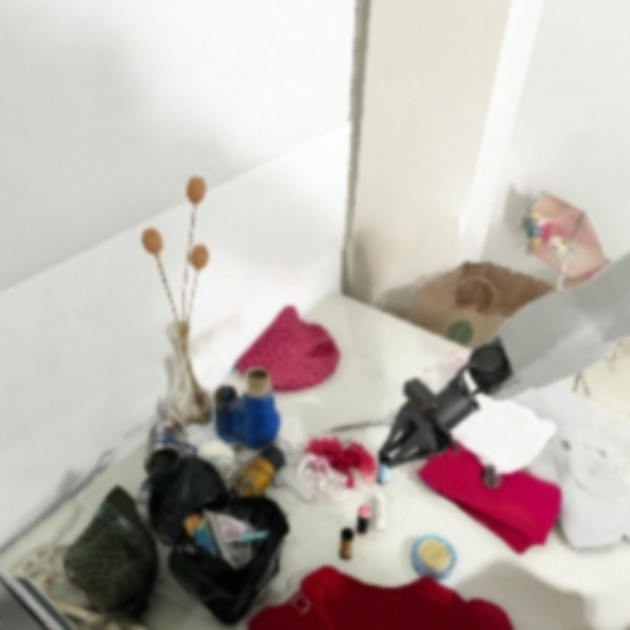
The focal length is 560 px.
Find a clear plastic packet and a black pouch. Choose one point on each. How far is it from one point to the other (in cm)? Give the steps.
Clear plastic packet: pixel (207, 526), depth ≈ 73.3 cm
Black pouch: pixel (169, 500), depth ≈ 80.4 cm
Offset in the image plane ≈ 6.5 cm
Depth offset = 80.4 - 73.3 = 7.1 cm
Distance = √(offset in the image plane² + depth offset²) = √(6.5² + 7.1²) = 9.6 cm
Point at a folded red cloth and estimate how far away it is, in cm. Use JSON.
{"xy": [524, 522], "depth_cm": 84.7}
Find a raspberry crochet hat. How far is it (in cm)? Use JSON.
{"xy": [306, 346], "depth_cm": 118.2}
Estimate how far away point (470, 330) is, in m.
1.256
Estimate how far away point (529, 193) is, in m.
2.273
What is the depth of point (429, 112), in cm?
110.5
